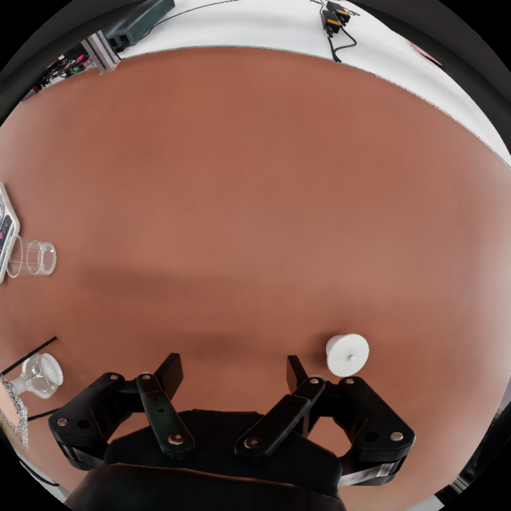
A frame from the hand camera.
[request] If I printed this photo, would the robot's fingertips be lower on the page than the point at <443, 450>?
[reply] No
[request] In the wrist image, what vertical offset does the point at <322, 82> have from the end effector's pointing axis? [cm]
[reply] 37.5 centimetres up
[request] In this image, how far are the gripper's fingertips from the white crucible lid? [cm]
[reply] About 12.3 centimetres
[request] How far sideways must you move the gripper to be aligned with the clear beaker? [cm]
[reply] 28.0 centimetres left
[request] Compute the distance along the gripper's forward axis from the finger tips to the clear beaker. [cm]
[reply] About 5.4 centimetres
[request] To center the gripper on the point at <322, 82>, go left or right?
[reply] Right
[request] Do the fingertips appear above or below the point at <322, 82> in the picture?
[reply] Below
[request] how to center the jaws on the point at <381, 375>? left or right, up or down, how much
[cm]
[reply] 20.0 centimetres right, 8.6 centimetres down
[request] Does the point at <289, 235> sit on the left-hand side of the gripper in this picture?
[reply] No
